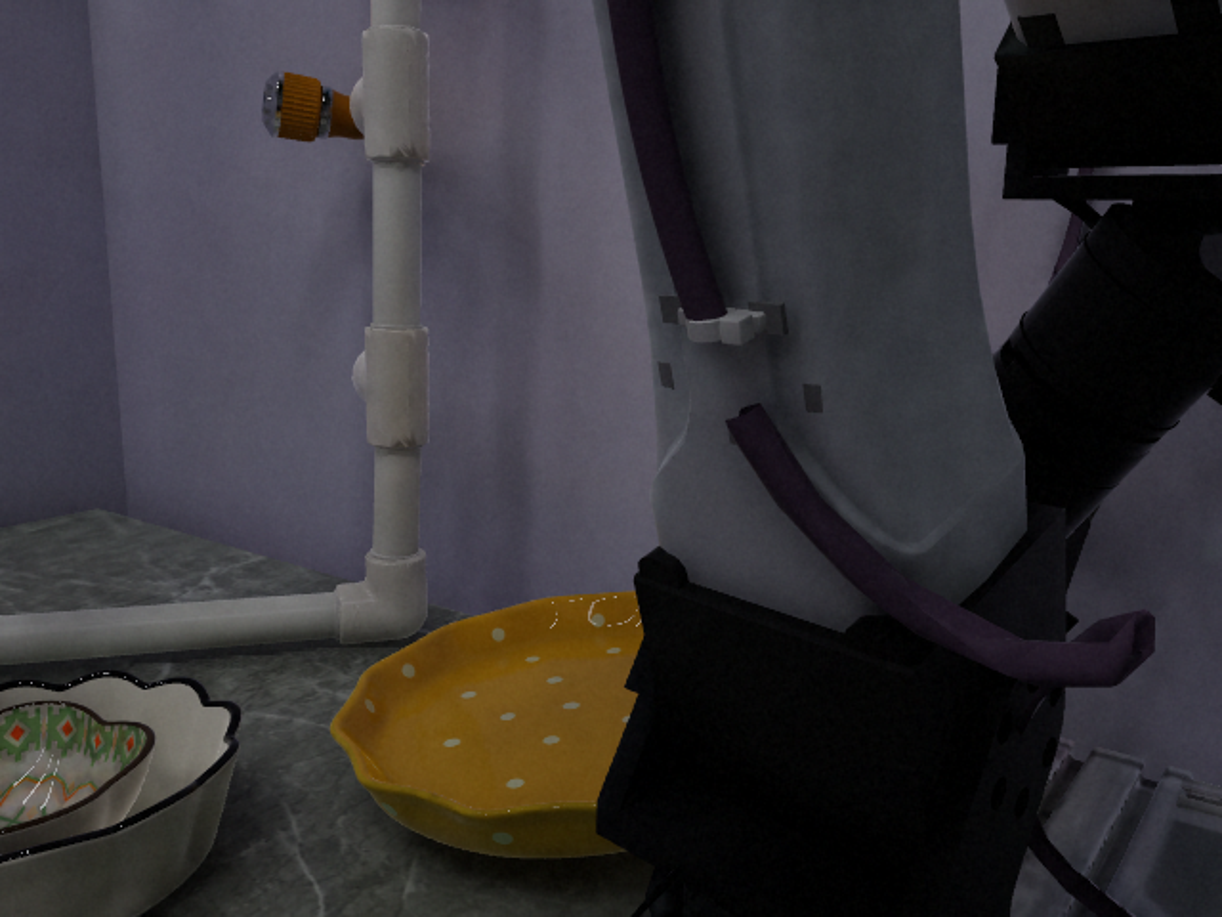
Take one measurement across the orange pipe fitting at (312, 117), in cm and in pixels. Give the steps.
True size ≈ 3.5 cm
Opposite edges: (309, 140), (319, 80)
Apparent size = sqrt((319 - 309)^2 + (140 - 80)^2) = 61 px
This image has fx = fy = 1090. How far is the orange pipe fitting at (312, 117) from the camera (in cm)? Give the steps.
Distance = focal length * true size / apparent size = 1090 * 3.5 / 61 = 62.5 cm
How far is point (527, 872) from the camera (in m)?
0.396
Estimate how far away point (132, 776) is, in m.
0.374
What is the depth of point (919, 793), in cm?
19.8
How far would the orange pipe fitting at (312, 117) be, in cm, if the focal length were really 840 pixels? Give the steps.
Distance = focal length * true size / apparent size = 840 * 3.5 / 61 = 48.2 cm
